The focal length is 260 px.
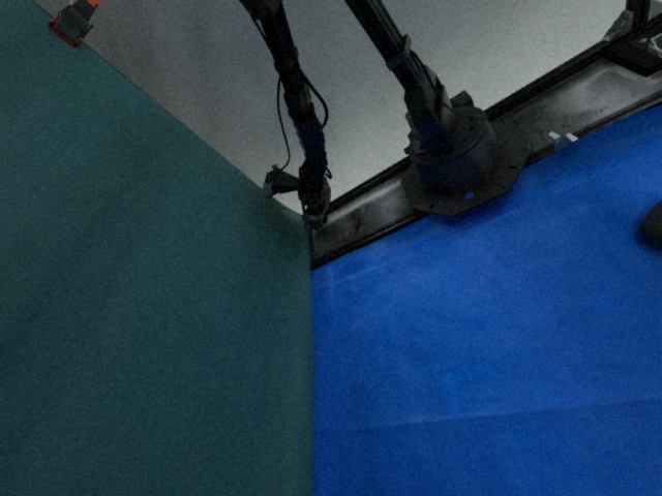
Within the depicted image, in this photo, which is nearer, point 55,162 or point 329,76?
point 55,162

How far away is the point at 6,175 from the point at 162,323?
0.753ft

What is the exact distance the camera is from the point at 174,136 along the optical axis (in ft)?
1.621

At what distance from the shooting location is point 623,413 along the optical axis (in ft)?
0.839

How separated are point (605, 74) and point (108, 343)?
0.832 metres

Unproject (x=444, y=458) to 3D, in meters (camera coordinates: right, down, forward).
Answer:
(0.140, 0.259, 0.321)

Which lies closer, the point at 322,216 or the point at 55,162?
the point at 55,162

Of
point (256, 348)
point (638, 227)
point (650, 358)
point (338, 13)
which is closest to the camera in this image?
point (650, 358)

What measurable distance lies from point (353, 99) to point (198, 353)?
0.709 m

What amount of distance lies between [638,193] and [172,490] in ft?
2.174

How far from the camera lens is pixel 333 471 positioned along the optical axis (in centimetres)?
39.0

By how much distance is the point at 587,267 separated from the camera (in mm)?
328

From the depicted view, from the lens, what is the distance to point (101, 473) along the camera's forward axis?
25.1cm

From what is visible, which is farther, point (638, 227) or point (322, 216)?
point (322, 216)

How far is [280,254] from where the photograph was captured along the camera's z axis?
60.1 centimetres

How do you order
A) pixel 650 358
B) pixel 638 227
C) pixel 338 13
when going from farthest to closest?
pixel 338 13 > pixel 638 227 > pixel 650 358

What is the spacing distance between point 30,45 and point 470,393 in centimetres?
74.7

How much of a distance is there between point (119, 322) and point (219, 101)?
636 millimetres

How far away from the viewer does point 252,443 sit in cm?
37.5

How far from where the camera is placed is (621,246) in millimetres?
318

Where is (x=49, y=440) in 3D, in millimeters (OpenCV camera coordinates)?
(-253, 173, 234)

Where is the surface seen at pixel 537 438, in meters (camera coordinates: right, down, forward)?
(0.224, 0.207, 0.282)

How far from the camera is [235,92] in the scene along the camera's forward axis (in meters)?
0.696
